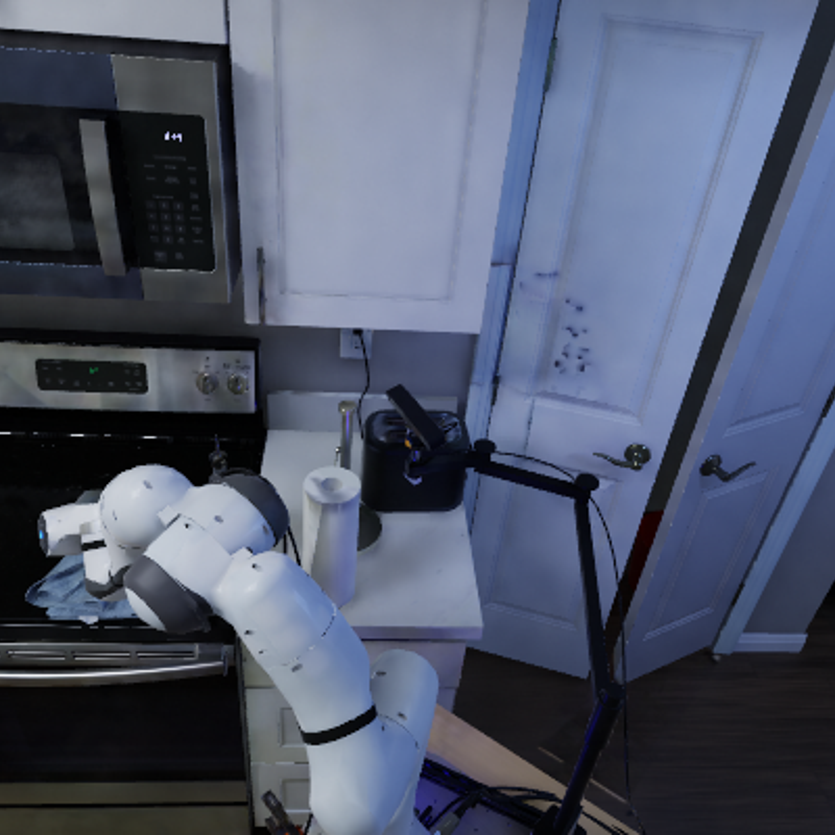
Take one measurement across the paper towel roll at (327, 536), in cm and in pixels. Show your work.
Real span ≈ 10.0 cm
Edge pixels: (303, 536), (356, 536)
Span in pixels = 356 − 303 = 53 px
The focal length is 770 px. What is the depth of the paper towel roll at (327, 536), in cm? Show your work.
Depth = focal length × real span / span in pixels = 770 × 10.0 / 53 = 145.3 cm
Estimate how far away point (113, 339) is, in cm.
175.4
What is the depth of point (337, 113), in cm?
124.7
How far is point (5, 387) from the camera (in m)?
1.749
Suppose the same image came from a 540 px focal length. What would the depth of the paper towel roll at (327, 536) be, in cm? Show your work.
Depth = focal length × real span / span in pixels = 540 × 10.0 / 53 = 101.9 cm
